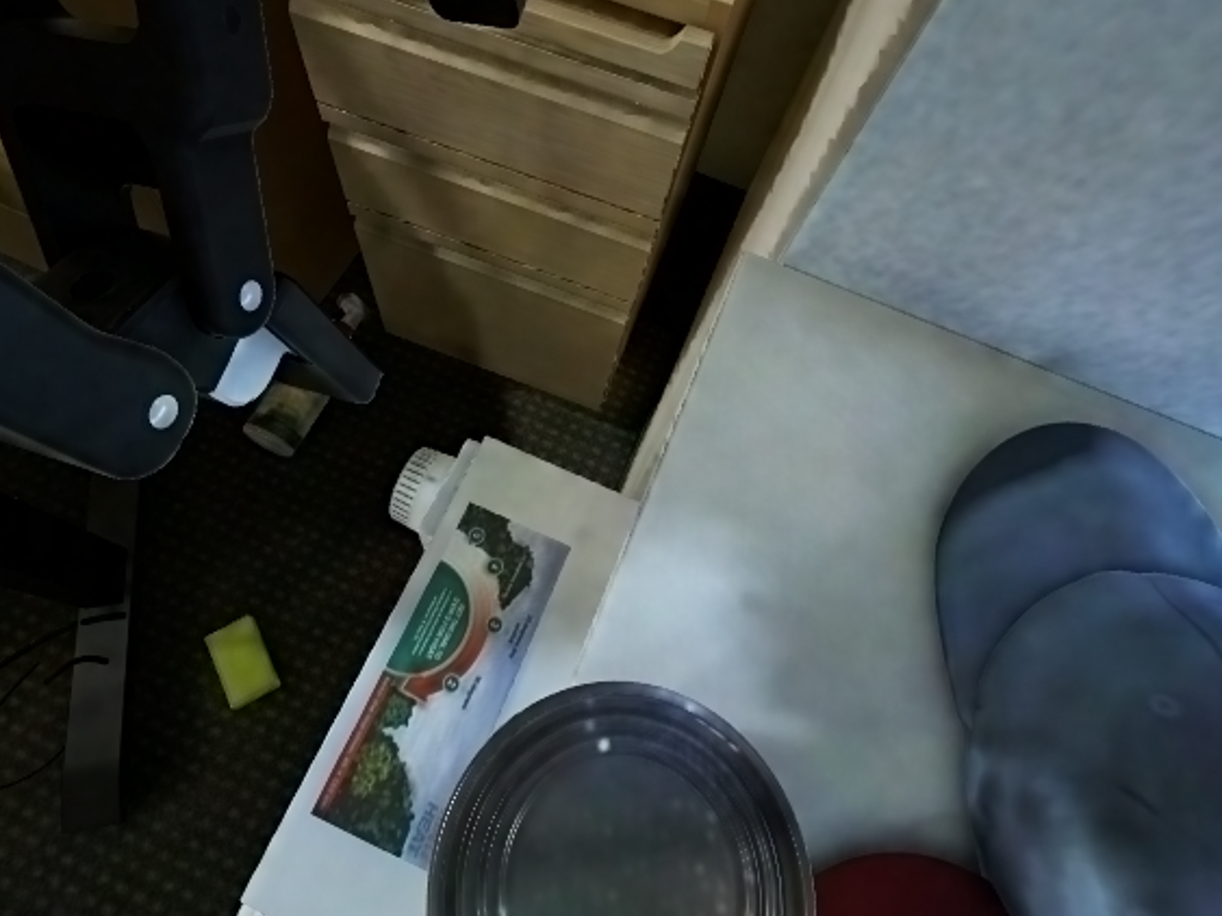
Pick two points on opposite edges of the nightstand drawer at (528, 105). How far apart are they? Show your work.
True span: about 38.4 cm
Endpoints: (295, 31), (680, 153)
Apparent span = sqrt((680 - 295)^2 + (153 - 31)^2) = 404 px
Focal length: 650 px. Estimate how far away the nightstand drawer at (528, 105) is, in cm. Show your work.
Distance from the camera = focal length * true span / apparent span = 650 * 38.4 / 404 = 61.8 cm
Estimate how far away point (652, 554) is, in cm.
26.7
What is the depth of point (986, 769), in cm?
23.4
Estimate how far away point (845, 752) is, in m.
0.24
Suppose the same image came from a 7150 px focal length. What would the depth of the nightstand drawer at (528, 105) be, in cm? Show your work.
Distance from the camera = focal length * true span / apparent span = 7150 * 38.4 / 404 = 679.6 cm
